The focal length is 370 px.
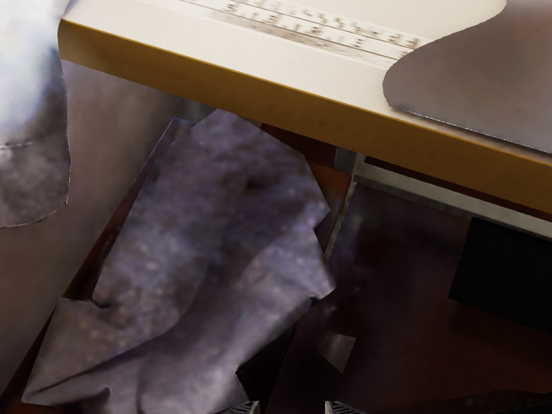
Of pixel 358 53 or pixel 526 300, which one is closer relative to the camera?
pixel 358 53

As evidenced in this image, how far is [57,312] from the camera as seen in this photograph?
479mm

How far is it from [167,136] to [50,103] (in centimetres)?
36.5

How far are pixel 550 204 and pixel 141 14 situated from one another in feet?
0.825

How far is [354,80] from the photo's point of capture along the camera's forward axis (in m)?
0.193

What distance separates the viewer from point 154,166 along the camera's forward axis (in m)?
0.564

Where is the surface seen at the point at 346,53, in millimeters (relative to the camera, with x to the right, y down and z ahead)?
(39, -83, 201)

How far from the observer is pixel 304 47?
0.670 ft

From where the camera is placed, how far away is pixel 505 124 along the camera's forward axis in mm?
172

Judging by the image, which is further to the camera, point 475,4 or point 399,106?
point 475,4

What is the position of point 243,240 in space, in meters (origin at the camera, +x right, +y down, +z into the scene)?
(-0.042, 0.044, 0.499)

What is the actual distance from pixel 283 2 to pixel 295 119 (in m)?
0.069

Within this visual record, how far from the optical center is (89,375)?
0.438 m

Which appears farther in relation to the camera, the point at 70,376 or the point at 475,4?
the point at 70,376

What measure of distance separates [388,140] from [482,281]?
0.758 metres

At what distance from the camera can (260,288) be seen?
0.469 metres

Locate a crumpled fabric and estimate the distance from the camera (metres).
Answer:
(135, 379), 0.434 metres

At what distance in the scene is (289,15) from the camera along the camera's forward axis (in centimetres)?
21.5
